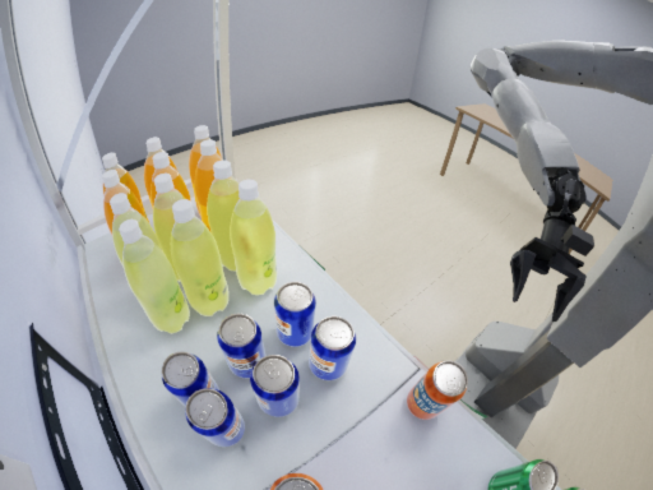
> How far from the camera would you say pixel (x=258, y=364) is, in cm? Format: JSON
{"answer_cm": 37.7}
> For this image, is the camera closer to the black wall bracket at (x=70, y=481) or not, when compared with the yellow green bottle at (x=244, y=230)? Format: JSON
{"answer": true}
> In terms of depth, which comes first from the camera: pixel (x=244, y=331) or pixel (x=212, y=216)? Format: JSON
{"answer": "pixel (x=244, y=331)"}
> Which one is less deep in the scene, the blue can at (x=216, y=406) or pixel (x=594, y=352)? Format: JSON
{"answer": "blue can at (x=216, y=406)"}
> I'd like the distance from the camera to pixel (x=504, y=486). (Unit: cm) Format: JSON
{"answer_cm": 29.6}
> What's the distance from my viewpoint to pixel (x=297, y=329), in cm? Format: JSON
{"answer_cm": 47.0}
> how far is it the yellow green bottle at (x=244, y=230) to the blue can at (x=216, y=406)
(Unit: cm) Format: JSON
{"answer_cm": 26.5}
